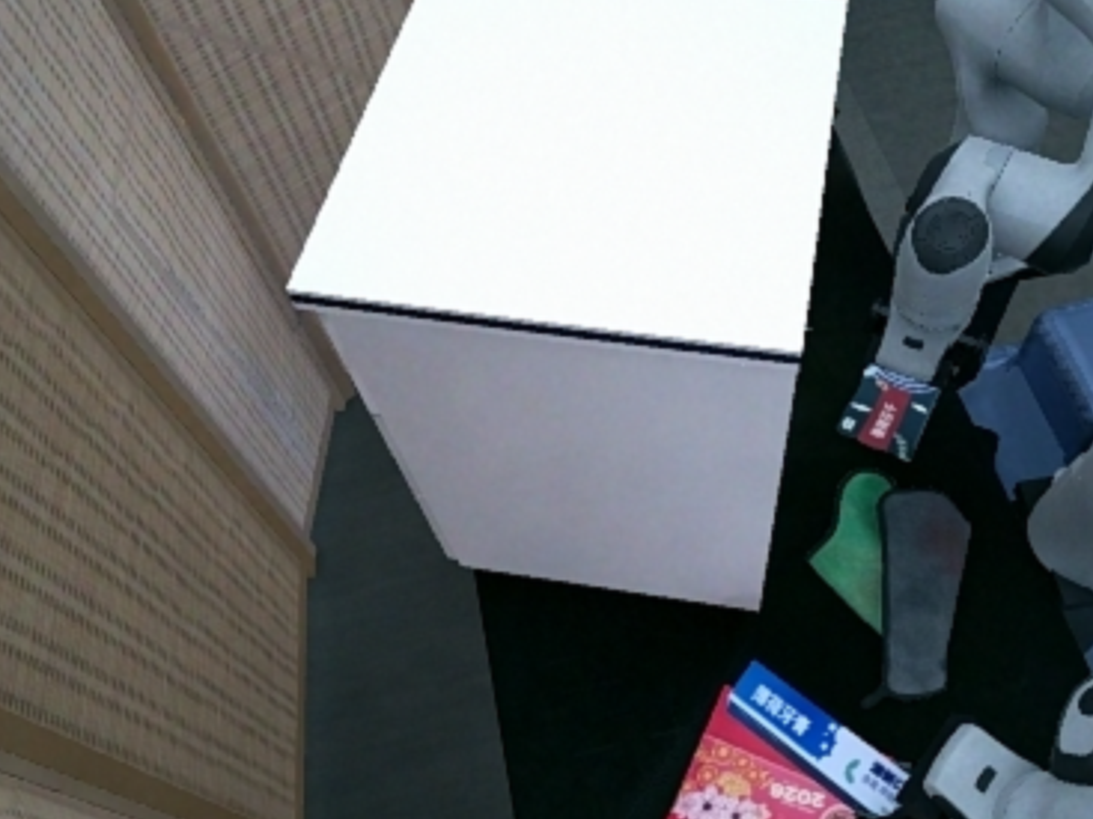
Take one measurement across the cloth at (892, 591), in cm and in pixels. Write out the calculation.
True size ≈ 15.2 cm
Edges: (828, 581), (955, 602)
Size in pixels = √((955 − 828)² + (602 − 581)²) = 129 px
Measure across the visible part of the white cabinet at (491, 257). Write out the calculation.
True size ≈ 39.4 cm
Edges: (313, 230), (806, 305)
Size in pixels = √((806 − 313)² + (305 − 230)²) = 499 px
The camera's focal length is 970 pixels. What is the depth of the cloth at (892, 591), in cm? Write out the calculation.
Distance = focal length × true size ÷ size in pixels = 970 × 15.2 ÷ 129 = 114.3 cm
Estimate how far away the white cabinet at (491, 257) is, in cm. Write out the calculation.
Distance = focal length × true size ÷ size in pixels = 970 × 39.4 ÷ 499 = 76.6 cm
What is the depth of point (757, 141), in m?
0.794
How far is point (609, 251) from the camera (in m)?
0.750
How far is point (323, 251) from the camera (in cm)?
77.0
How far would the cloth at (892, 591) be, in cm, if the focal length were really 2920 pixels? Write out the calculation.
Distance = focal length × true size ÷ size in pixels = 2920 × 15.2 ÷ 129 = 344.1 cm
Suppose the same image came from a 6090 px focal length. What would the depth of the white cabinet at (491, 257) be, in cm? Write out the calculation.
Distance = focal length × true size ÷ size in pixels = 6090 × 39.4 ÷ 499 = 480.9 cm
